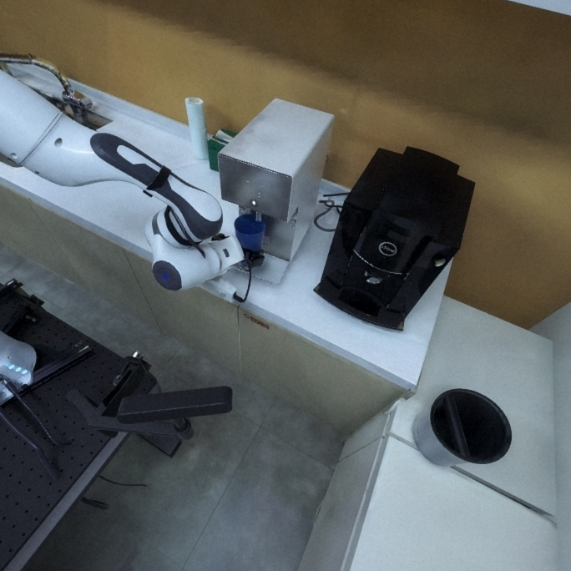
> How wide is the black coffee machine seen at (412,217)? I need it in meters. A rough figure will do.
Around 0.27 m across.
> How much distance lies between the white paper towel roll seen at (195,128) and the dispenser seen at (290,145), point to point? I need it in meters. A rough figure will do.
The distance is about 0.66 m.
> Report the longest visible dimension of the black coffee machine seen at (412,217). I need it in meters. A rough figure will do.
around 0.49 m
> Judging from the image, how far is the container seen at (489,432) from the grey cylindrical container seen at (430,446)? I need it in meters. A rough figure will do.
It's about 0.15 m.
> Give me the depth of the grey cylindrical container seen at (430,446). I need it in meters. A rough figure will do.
The depth is 0.80 m.
